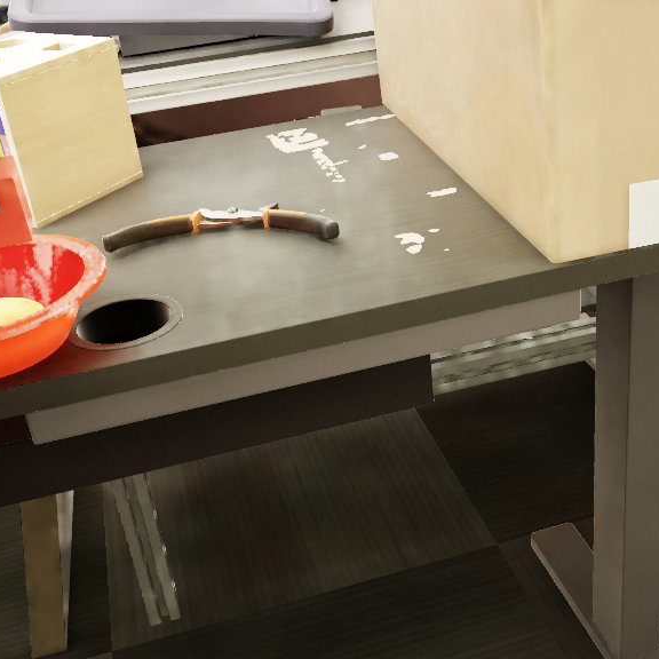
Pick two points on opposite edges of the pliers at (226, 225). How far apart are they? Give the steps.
Physical size: about 18.4 cm
Edges: (113, 232), (329, 219)
Apparent size = sqrt((329 - 113)^2 + (232 - 219)^2) = 216 px
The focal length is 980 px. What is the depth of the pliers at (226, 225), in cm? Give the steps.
Distance from the camera = focal length * physical size / apparent size = 980 * 18.4 / 216 = 83.5 cm
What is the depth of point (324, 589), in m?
1.485
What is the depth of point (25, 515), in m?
1.318
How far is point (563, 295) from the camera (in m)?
0.742
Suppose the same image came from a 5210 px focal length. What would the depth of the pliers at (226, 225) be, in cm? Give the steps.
Distance from the camera = focal length * physical size / apparent size = 5210 * 18.4 / 216 = 443.8 cm
